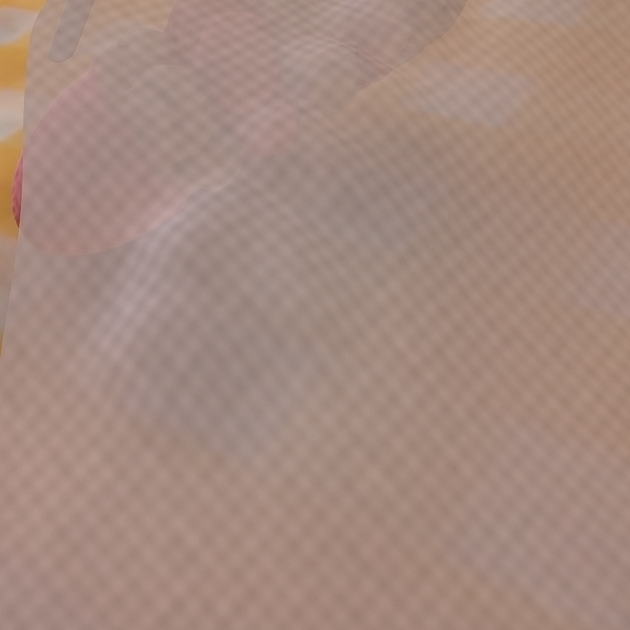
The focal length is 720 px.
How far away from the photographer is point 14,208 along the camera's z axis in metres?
0.122

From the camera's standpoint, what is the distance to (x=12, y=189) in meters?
0.122

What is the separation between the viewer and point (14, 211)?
124 mm

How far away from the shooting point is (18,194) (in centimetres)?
11.8

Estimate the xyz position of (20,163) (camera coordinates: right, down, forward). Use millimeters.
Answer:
(-48, -25, 117)

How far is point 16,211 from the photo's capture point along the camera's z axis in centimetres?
12.1

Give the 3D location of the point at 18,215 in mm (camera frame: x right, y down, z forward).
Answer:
(-50, -17, 120)

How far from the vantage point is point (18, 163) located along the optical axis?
0.118 meters

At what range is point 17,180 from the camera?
0.118 meters

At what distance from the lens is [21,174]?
116 mm

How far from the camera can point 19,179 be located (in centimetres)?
11.6
